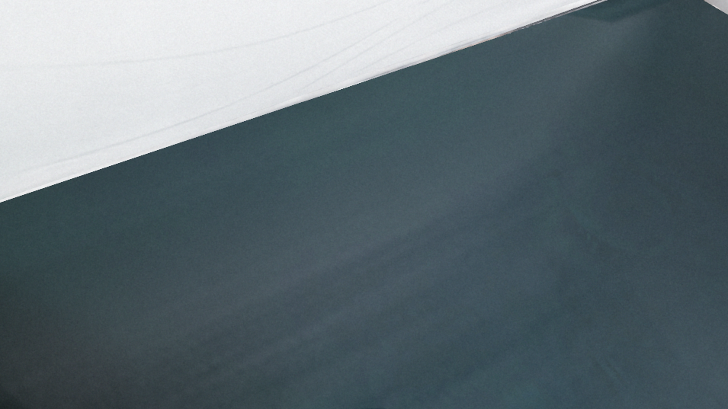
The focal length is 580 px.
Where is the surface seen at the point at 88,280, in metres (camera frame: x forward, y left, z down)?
(0.383, 0.184, 0.051)

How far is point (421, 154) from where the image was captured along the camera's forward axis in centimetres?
47.0

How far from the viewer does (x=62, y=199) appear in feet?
1.40

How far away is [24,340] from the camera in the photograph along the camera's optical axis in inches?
13.99

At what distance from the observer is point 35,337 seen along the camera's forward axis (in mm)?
357

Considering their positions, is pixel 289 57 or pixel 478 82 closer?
pixel 289 57

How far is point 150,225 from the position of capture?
0.41m

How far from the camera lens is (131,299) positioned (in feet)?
1.23

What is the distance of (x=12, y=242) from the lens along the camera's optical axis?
400mm

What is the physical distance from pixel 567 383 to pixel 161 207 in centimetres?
30.3

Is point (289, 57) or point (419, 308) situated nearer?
point (419, 308)

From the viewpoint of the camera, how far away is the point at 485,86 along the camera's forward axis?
0.53 meters

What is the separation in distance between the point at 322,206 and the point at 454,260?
0.11 metres

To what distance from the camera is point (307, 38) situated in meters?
0.49

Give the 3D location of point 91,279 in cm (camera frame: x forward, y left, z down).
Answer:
(38.4, 18.2, 5.0)

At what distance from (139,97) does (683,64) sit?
502 millimetres

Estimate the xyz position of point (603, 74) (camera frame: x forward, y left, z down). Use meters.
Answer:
(0.548, -0.227, -0.124)

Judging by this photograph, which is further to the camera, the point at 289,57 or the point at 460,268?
the point at 289,57

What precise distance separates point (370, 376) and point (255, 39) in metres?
0.28

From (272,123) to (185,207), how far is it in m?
0.11

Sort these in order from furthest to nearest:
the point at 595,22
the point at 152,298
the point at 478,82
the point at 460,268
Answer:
the point at 595,22, the point at 478,82, the point at 460,268, the point at 152,298

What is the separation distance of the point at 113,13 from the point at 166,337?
21.9cm

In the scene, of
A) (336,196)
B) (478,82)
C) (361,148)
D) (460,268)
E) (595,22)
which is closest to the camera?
(460,268)
